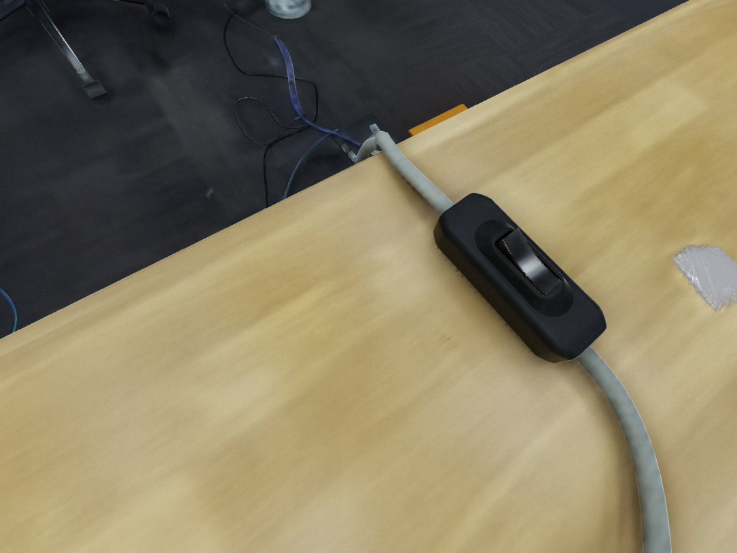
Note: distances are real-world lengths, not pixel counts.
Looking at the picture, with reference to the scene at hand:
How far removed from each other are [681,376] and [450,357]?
0.264 feet

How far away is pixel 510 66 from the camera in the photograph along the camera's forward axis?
4.165 feet

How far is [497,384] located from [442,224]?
0.183 feet

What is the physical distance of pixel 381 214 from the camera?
0.452 ft

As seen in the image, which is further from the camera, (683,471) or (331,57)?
(331,57)

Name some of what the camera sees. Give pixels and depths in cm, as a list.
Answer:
- inline switch cable (440, 202): 12.9 cm
- black inline switch (504, 268): 11.1 cm
- desk lamp cable (627, 419): 10.6 cm

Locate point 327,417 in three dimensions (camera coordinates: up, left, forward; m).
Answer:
(-0.043, 0.012, 0.110)

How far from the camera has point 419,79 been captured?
1211 millimetres

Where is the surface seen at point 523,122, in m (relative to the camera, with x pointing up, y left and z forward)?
(0.071, -0.072, 0.161)

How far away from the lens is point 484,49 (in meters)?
1.293

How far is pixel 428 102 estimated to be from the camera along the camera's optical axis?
3.848ft

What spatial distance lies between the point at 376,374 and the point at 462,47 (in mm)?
1510

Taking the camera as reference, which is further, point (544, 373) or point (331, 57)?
point (331, 57)

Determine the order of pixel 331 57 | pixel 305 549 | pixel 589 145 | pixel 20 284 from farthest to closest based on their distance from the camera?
pixel 331 57 → pixel 20 284 → pixel 589 145 → pixel 305 549

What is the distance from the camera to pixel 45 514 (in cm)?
9.7

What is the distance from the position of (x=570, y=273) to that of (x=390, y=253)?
69 millimetres

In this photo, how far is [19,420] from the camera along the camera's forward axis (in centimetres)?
10.4

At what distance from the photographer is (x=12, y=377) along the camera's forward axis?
108 millimetres
